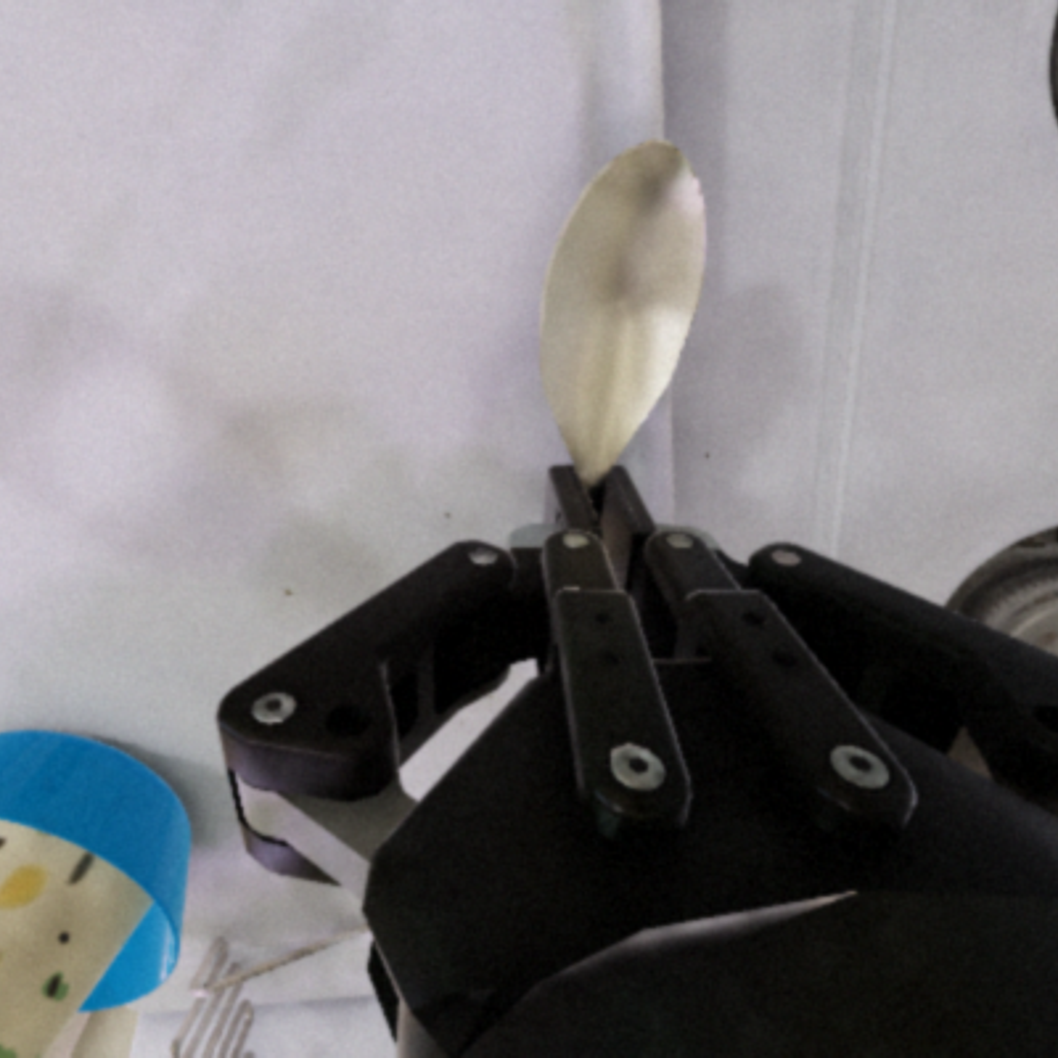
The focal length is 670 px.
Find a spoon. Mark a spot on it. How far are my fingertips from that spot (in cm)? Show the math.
Where the fingertips would meet: at (583, 499), depth ≈ 17.2 cm
Spoon: at (622, 318), depth ≈ 14.9 cm
Ahead = object depth − fingertip depth = 14.9 − 17.2 = -2.3 cm
Right of the fingertips ≈ 0.5 cm
Down from the fingertips ≈ -3.9 cm
Straight-line distance = √(ahead² + right² + down²) = √((-2.3)² + 0.5² + (-3.9)²) = 4.6 cm
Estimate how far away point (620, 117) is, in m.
0.155
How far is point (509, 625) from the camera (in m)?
0.121
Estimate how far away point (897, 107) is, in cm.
21.0
